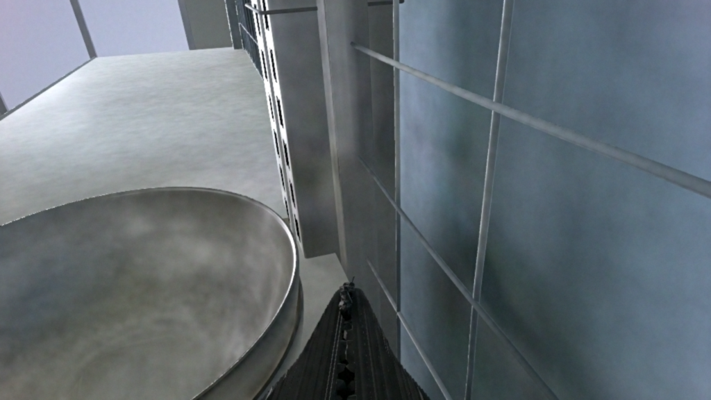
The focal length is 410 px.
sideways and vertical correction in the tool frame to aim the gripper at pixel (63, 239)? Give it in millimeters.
To center pixel (63, 239) on the tool axis, the gripper moves 118 millimeters left and 22 millimeters down.
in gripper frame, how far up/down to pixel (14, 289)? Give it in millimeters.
The up/down move of the end effector in its own frame that lines it up with pixel (14, 289) is 30 millimeters down.
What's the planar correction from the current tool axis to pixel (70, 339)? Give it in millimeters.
To line the gripper up with pixel (70, 339) in its own frame, it should move 108 millimeters left and 49 millimeters down.
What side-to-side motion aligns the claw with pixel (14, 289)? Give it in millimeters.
The lateral offset of pixel (14, 289) from the gripper fingertips is 127 millimeters left.
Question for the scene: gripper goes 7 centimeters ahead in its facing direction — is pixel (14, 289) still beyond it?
no
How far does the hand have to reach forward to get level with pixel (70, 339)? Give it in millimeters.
For the fingertips to be even with pixel (70, 339), the arm must advance 30 millimeters.
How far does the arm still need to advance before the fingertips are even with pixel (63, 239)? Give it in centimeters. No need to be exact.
Ignoring sideways offset, pixel (63, 239) is ahead of the fingertips along the gripper's pointing direction by 6 centimeters.
